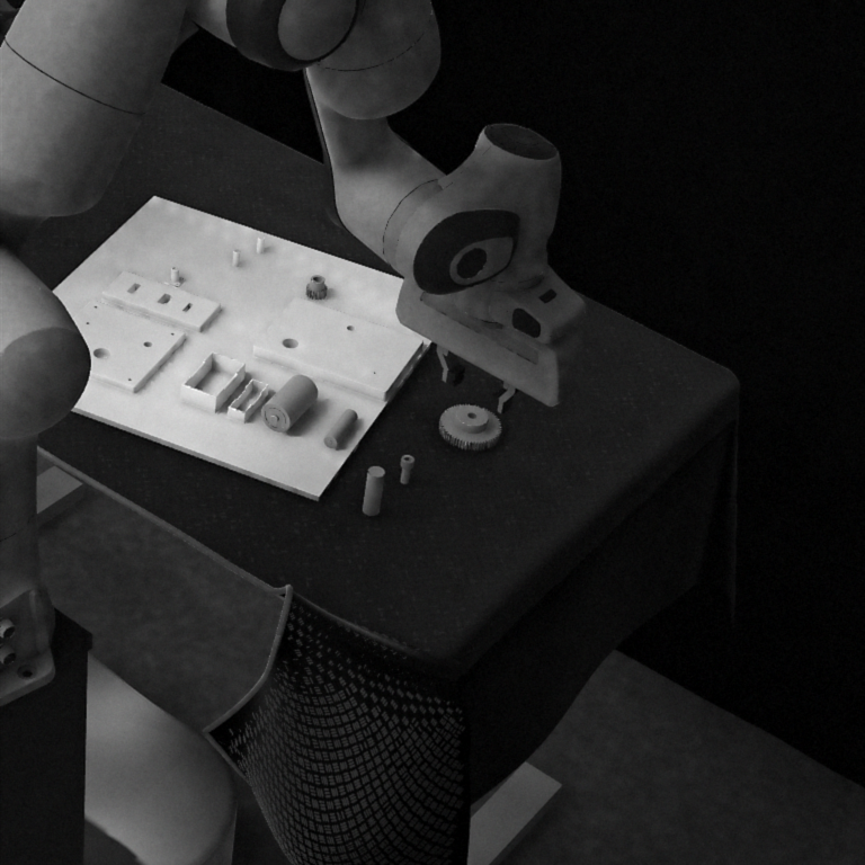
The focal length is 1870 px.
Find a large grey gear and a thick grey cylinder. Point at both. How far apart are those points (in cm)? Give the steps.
Large grey gear: pixel (463, 419), depth ≈ 187.8 cm
Thick grey cylinder: pixel (292, 399), depth ≈ 183.9 cm
Gap across the image ≈ 17.0 cm
Depth gap = 187.8 - 183.9 = 3.9 cm
Total distance = √(gap across the image² + depth gap²) = √(17.0² + 3.9²) = 17.4 cm
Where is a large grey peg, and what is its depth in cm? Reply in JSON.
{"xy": [374, 484], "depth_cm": 175.3}
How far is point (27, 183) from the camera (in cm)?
130.2
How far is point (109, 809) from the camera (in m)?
2.09
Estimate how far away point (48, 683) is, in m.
1.60
